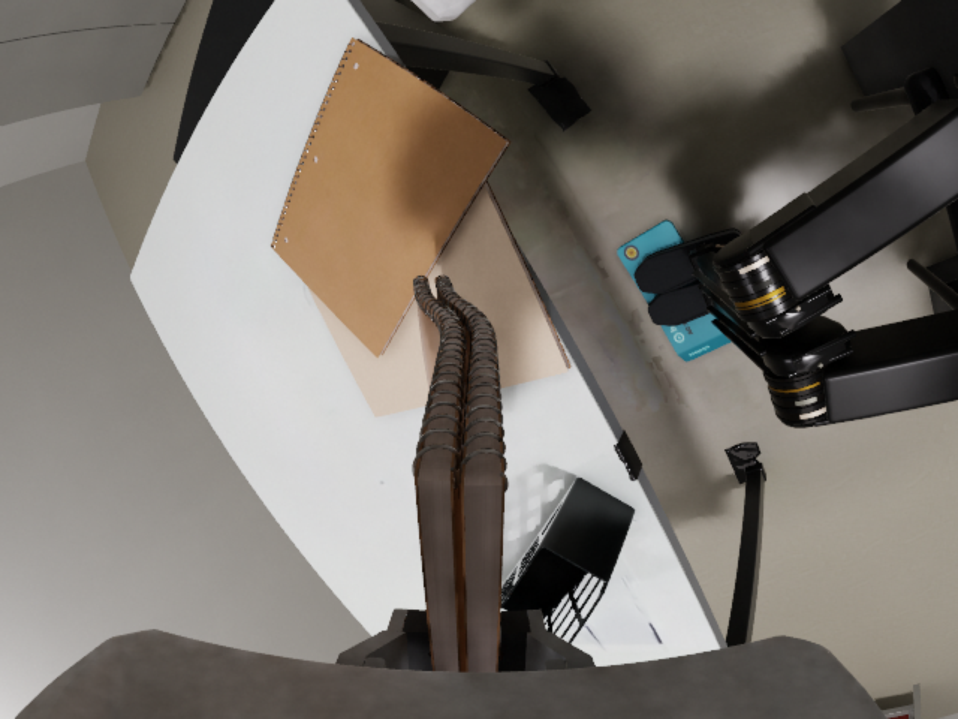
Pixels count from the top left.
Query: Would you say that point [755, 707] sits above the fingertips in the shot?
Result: No.
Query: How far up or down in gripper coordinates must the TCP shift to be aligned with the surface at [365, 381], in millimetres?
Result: You'd move 54mm up.
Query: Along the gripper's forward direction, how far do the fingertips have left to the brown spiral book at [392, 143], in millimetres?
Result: 261mm or so.
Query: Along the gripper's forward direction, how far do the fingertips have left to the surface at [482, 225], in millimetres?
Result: 261mm or so.
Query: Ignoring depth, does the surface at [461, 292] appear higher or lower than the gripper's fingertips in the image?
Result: The surface at [461, 292] is higher in the image.
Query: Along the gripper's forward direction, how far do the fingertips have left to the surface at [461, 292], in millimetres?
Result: 300mm or so.
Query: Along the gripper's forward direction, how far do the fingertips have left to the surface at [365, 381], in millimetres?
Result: 414mm or so.
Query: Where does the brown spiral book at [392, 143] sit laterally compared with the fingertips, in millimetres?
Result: Best guess: 73mm left.
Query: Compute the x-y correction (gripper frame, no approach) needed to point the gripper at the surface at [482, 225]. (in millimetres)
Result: Move 7mm right and 199mm up.
